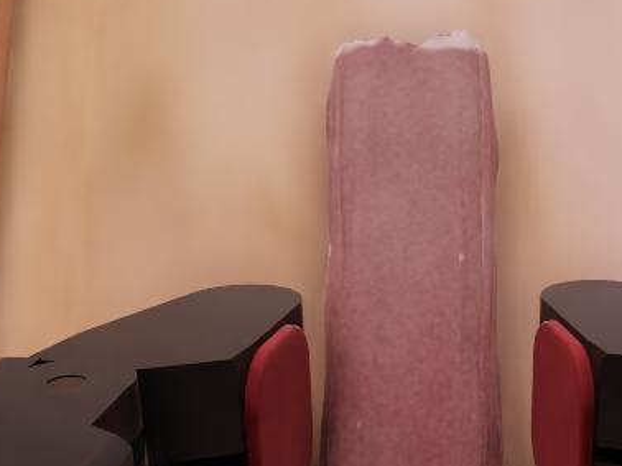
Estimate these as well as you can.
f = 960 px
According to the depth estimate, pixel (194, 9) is 26.4 centimetres from the camera.
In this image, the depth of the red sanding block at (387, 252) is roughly 20.9 centimetres.
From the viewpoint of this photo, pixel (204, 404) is 16.3 centimetres away.
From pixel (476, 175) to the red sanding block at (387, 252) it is 2.8 centimetres.
